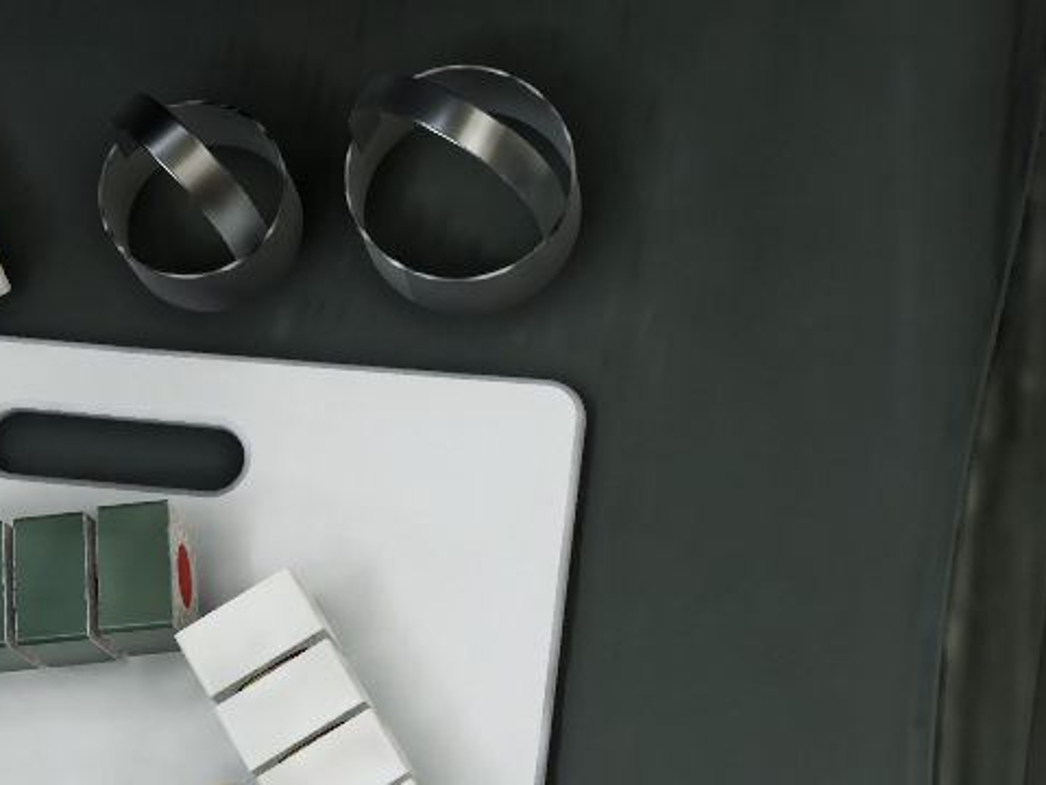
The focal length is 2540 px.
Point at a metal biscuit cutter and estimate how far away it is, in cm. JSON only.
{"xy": [419, 99], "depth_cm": 70.5}
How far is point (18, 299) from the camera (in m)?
0.780
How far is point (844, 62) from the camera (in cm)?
78.8
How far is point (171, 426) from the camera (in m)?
0.765
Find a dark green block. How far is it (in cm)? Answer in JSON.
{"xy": [138, 576], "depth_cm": 70.6}
